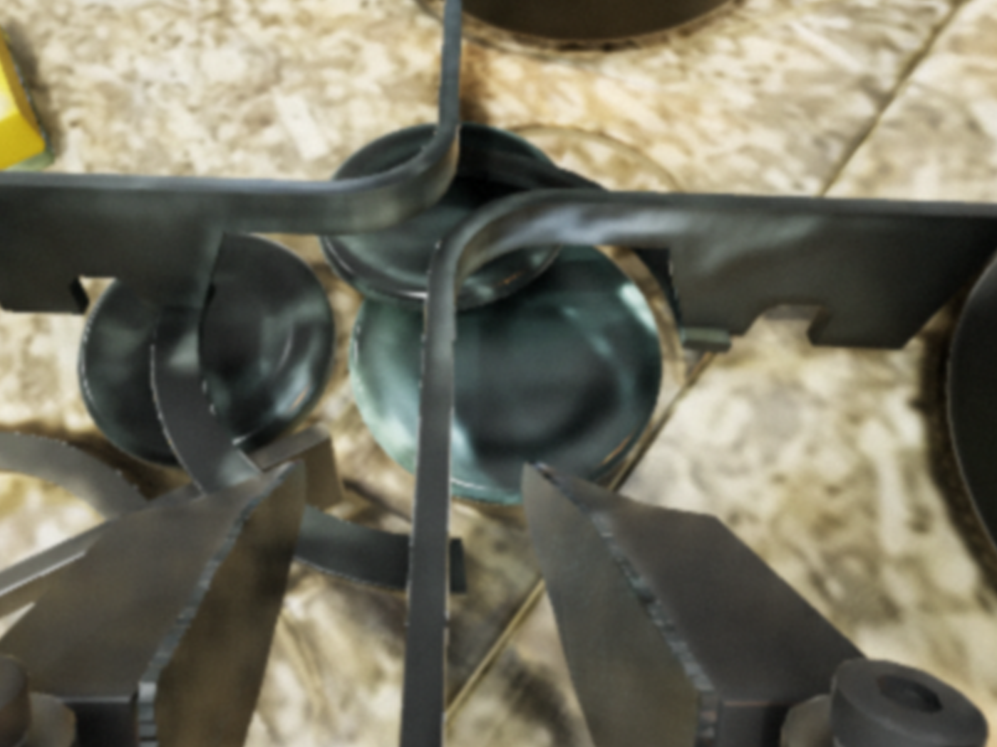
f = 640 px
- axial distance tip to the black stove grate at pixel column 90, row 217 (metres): 0.051
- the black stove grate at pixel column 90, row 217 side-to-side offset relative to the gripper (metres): left 0.070
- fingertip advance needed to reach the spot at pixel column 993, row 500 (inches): 1.2
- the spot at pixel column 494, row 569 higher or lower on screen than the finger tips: lower
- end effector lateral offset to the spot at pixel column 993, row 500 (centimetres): right 12.0
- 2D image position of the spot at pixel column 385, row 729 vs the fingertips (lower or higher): lower
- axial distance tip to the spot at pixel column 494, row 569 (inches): 2.3
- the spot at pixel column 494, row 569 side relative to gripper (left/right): right
